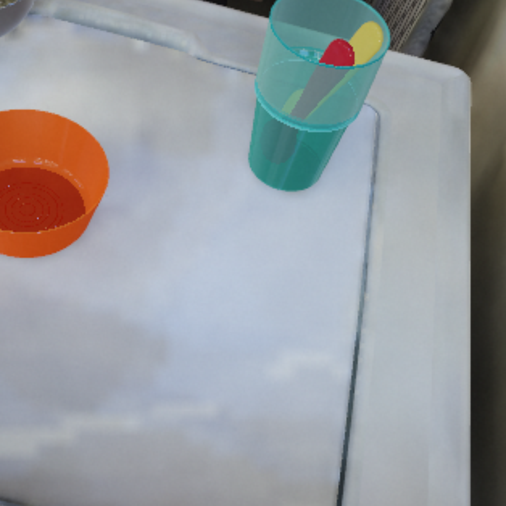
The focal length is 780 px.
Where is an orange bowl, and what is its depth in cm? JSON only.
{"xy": [50, 165], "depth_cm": 62.1}
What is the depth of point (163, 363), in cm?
53.8
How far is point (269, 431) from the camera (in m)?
0.519
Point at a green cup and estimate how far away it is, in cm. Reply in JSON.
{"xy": [300, 100], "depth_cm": 55.2}
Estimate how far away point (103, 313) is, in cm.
55.5
